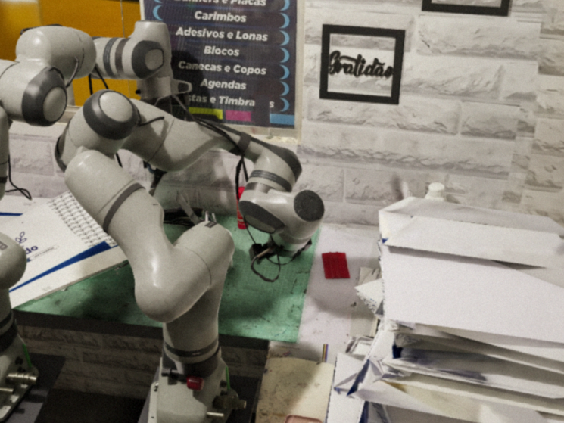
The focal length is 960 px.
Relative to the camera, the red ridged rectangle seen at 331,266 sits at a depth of 8 feet.
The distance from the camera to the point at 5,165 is 6 feet.
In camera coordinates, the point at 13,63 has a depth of 6 feet.
